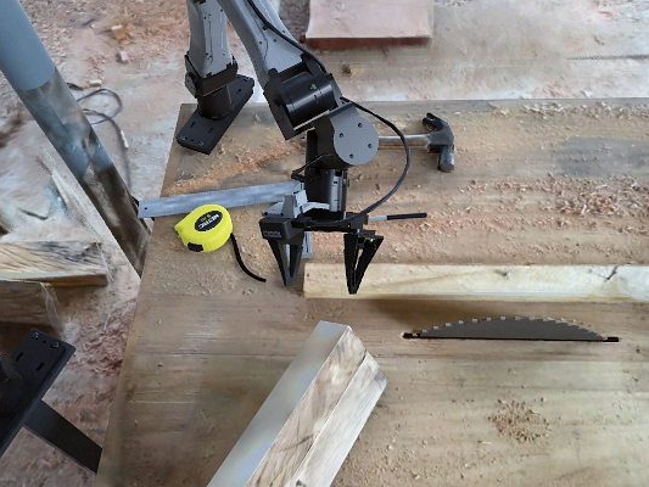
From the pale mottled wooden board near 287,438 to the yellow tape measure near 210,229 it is 0.42 meters.
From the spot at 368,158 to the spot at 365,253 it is 0.13 meters.
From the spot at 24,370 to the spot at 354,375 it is 0.49 meters.
